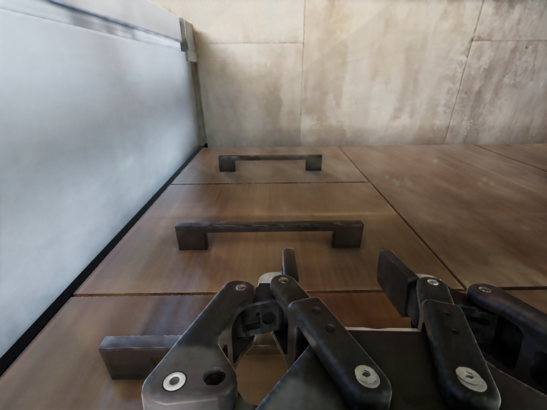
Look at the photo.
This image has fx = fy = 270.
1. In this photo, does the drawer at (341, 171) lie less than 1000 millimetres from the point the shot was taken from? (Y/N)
Y.
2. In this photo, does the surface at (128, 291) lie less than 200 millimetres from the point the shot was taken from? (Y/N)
N.
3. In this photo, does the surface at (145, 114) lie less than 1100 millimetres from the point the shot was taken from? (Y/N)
Y.
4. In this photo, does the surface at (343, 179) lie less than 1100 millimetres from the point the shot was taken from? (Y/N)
Y.
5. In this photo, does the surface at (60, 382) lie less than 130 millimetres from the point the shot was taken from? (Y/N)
N.
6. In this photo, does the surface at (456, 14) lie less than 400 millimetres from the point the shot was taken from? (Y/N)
N.
